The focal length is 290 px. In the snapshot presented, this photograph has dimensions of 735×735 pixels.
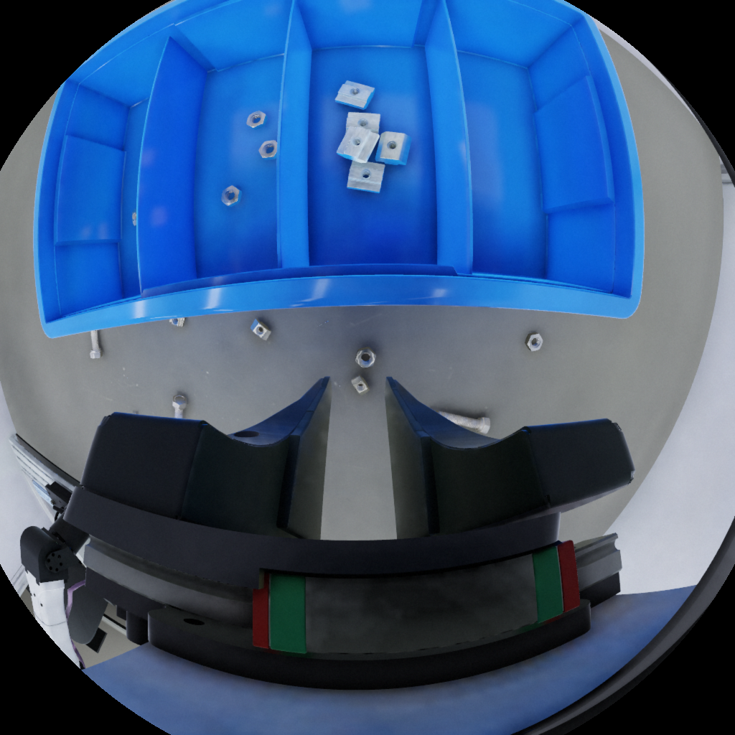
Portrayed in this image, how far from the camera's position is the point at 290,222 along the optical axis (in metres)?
0.12

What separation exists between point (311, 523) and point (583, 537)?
1.475ft

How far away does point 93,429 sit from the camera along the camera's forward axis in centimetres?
22.5

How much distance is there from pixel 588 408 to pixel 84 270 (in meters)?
0.43

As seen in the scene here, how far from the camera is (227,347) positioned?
192mm

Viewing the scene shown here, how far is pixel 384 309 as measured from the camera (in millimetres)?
184

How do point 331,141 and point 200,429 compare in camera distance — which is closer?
point 200,429

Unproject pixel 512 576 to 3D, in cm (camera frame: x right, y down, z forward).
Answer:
(1.3, 1.9, 1.9)

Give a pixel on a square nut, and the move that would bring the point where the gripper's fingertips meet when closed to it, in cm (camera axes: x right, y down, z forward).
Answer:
(352,151), offset (-0.5, -12.4, -0.9)

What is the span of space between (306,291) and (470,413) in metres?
0.17

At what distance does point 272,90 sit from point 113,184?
14.1 centimetres

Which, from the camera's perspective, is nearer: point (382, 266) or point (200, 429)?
point (200, 429)

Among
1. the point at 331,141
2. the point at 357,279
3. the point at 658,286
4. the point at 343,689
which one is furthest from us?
the point at 658,286

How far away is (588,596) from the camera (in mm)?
22

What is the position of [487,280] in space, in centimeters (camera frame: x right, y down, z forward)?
(4.3, -3.1, 9.4)

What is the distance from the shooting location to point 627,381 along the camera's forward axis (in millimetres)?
202

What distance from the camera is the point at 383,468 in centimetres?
22.8

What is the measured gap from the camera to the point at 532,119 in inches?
4.97

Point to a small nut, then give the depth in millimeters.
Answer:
(357, 175), 140 millimeters
